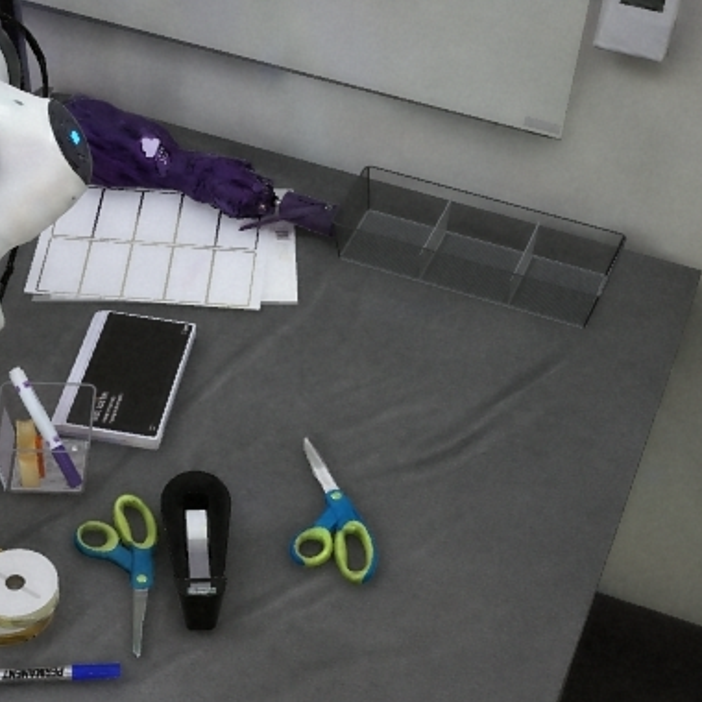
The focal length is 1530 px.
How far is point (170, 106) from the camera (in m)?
2.033
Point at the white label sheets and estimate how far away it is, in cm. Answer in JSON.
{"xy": [152, 252], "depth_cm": 186.7}
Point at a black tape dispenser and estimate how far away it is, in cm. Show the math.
Pixel: (198, 560)
Opposite edges: (195, 471), (195, 631)
Apparent span = 631 - 471 = 160 px
True span ≈ 16.6 cm
Depth = focal length * true span / apparent span = 1530 * 16.6 / 160 = 158.7 cm
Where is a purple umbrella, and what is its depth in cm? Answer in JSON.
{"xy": [106, 128], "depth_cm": 190.9}
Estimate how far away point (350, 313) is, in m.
1.811
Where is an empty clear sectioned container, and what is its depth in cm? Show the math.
Pixel: (577, 255)
Opposite edges: (340, 206), (607, 282)
Apparent span = sqrt((607 - 340)^2 + (282 - 206)^2) = 278 px
True span ≈ 33.8 cm
Depth = focal length * true span / apparent span = 1530 * 33.8 / 278 = 186.0 cm
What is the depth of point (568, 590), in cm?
154.5
